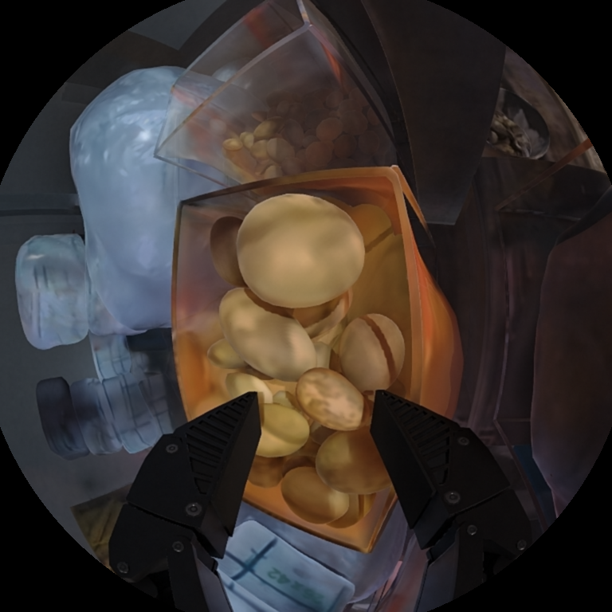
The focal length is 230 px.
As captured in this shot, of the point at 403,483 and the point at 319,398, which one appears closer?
the point at 403,483

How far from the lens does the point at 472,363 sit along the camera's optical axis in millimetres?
400

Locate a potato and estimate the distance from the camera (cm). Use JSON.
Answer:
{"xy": [272, 347], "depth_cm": 13.0}

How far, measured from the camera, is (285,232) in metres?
0.10

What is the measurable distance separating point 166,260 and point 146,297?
15.7cm

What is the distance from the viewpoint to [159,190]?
35.8cm

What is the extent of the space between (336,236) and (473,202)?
419 mm

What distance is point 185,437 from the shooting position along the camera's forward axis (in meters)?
0.07

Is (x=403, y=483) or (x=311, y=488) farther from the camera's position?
(x=311, y=488)

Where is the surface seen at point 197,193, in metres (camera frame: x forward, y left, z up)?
(0.418, 0.240, 0.249)

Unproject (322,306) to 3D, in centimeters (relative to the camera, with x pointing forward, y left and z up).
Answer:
(18.1, -1.3, 0.0)

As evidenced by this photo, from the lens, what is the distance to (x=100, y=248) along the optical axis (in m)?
0.38

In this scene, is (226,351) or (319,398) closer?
(319,398)

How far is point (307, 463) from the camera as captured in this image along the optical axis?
179mm

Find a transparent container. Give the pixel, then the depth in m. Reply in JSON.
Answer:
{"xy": [233, 125], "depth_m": 0.194}

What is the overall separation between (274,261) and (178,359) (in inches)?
6.05

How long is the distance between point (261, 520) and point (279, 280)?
643 mm

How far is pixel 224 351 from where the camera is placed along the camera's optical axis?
0.610 feet

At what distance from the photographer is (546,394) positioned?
0.10 metres
